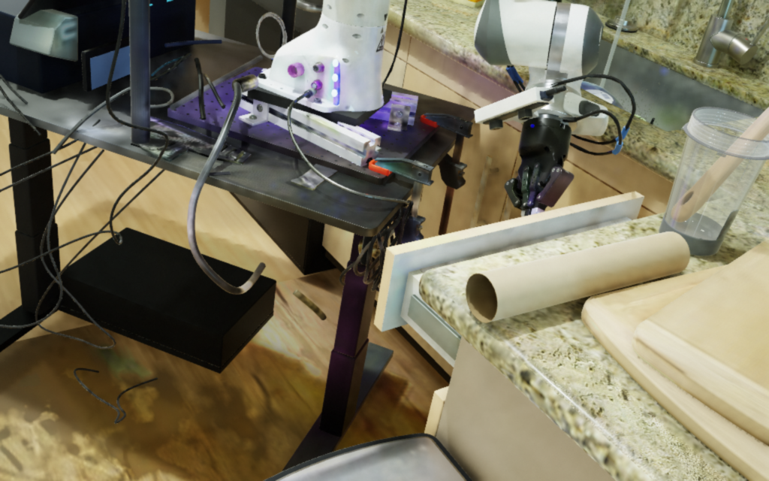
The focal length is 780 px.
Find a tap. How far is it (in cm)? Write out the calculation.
Pixel: (712, 43)
Endpoints: (707, 67), (727, 18)
Size in the image = √((727 - 707)² + (67 - 18)²) = 53 px
Actual size ≈ 10.9 cm
Distance from the camera = focal length · actual size / size in the image = 780 · 10.9 / 53 = 160.4 cm
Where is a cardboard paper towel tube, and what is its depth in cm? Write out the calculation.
Pixel: (585, 280)
Endpoints: (573, 252), (583, 297)
Size in the image = √((583 - 573)² + (297 - 252)²) = 46 px
Actual size ≈ 4.7 cm
Distance from the camera = focal length · actual size / size in the image = 780 · 4.7 / 46 = 79.7 cm
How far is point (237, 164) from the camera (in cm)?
122.5
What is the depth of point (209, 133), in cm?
130.8
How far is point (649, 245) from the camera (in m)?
0.844
